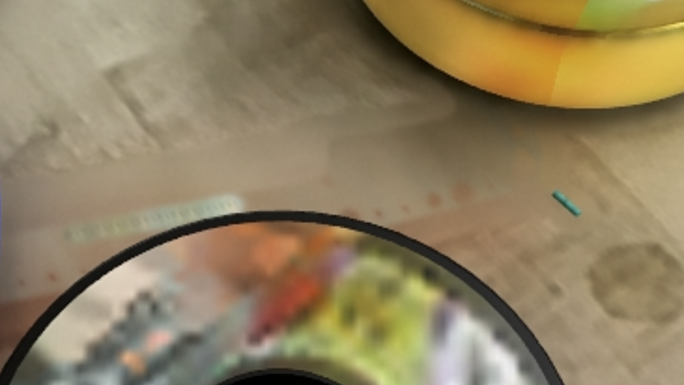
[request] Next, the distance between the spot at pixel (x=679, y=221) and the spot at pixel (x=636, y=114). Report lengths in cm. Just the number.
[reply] 1.7
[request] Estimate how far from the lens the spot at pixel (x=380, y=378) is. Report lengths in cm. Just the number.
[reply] 13.9
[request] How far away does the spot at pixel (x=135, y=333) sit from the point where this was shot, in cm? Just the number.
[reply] 14.0
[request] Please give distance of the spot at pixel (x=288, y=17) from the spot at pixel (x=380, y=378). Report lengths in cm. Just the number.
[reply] 9.7
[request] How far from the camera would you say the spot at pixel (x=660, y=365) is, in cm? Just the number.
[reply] 20.0
